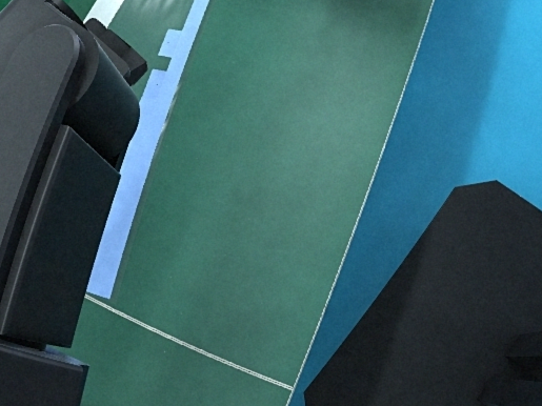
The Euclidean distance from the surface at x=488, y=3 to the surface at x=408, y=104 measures 41 centimeters.
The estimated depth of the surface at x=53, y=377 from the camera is 23 centimeters.
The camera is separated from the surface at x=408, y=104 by 135 centimeters.
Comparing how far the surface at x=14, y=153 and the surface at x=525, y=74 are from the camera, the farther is the surface at x=525, y=74.
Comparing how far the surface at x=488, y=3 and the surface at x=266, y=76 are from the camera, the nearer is the surface at x=266, y=76.
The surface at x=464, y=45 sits 138 centimeters from the camera.
